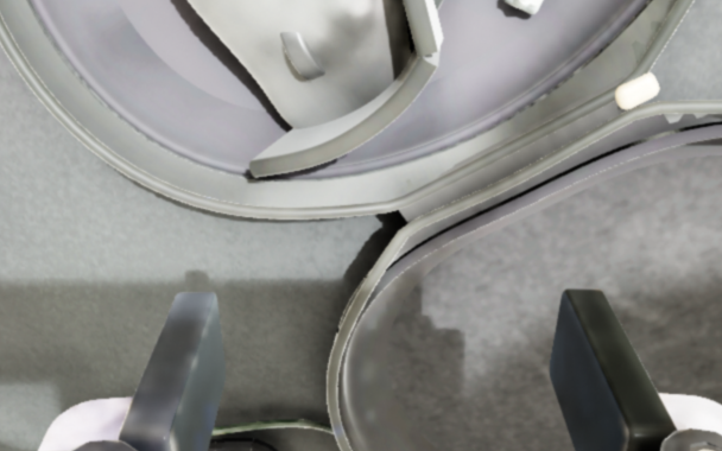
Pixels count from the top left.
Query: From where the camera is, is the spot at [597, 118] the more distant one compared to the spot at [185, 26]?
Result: No
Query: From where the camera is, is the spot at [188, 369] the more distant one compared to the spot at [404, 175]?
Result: No
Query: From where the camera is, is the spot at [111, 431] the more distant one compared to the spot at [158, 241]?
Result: No
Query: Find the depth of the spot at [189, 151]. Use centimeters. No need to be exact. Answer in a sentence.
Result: Judging by eye, the spot at [189, 151] is 21 centimetres from the camera.
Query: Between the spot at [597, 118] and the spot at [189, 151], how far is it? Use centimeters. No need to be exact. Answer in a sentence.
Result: The 3D distance between the spot at [189, 151] and the spot at [597, 118] comes to 12 centimetres.
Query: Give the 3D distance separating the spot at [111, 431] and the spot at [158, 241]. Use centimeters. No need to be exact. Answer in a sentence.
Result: In the real scene, the spot at [111, 431] and the spot at [158, 241] are separated by 16 centimetres, point to point.
